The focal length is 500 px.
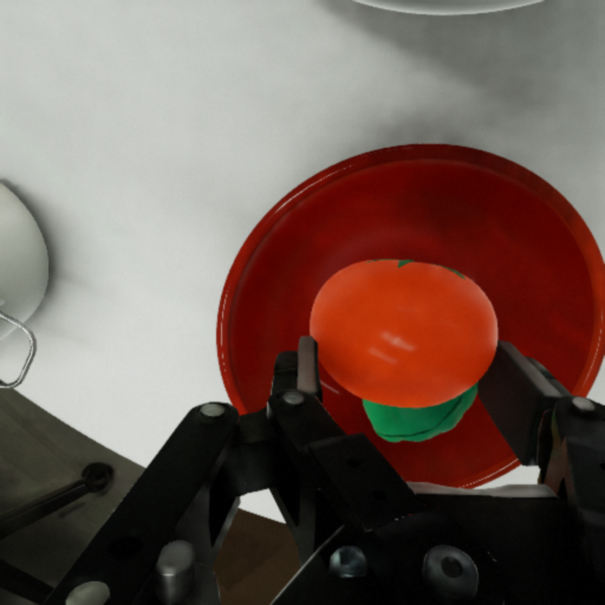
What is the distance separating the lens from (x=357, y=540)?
0.08 metres

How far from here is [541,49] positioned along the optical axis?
0.22 m

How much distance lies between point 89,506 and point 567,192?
125.8 cm

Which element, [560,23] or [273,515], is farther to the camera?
[273,515]

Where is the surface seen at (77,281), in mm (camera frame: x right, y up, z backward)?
(-113, 10, -254)

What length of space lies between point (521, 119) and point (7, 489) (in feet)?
4.36

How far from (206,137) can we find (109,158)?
1.82 inches

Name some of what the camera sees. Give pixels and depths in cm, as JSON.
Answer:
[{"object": "orange red toy vegetable", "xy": [410, 336], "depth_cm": 13.4}]

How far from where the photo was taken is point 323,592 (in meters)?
0.07

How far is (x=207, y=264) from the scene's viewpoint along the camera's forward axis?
25.0 cm

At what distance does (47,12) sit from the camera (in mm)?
211

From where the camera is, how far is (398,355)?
13.5cm

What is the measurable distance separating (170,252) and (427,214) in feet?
0.41

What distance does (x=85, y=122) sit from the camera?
0.742ft

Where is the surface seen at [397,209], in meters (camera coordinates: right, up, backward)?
(0.043, 0.042, -0.230)

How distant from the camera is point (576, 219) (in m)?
0.18

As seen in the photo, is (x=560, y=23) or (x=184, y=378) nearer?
(x=560, y=23)

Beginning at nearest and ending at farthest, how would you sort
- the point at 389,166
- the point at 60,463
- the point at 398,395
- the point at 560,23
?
the point at 398,395
the point at 389,166
the point at 560,23
the point at 60,463
